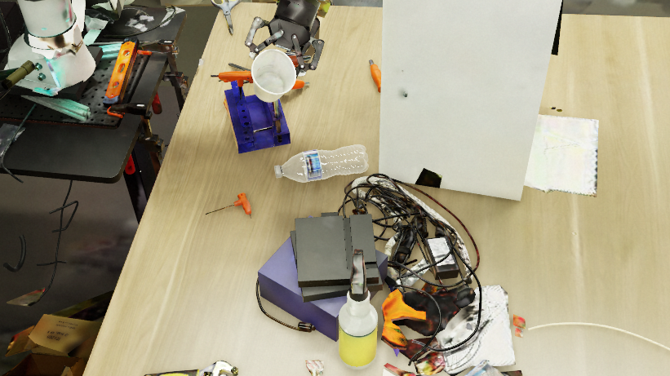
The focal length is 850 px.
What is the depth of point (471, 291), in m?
1.60
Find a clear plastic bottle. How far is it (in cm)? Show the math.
Location: (345, 157)
Opposite edges: (280, 170), (367, 156)
Span in the image = sqrt((367 - 280)^2 + (170 - 156)^2) = 88 px
True span ≈ 18.9 cm
Depth = focal length * true span / span in the image = 850 * 18.9 / 88 = 182.6 cm
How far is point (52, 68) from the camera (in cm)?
192.4
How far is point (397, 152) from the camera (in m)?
1.78
